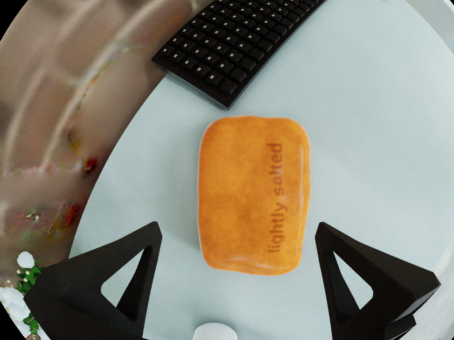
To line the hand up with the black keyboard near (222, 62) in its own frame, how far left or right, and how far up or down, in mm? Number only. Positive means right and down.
-21, -112
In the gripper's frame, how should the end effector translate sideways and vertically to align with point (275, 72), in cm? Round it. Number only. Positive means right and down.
4, -10
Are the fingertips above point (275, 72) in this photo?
No
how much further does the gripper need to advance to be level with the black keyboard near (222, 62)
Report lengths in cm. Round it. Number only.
15
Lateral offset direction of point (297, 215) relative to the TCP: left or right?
right
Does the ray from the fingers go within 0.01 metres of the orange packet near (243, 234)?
No
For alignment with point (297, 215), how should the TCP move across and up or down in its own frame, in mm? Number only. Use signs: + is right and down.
46, 11
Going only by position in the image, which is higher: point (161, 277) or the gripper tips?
The gripper tips
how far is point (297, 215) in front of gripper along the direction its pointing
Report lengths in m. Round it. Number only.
0.03
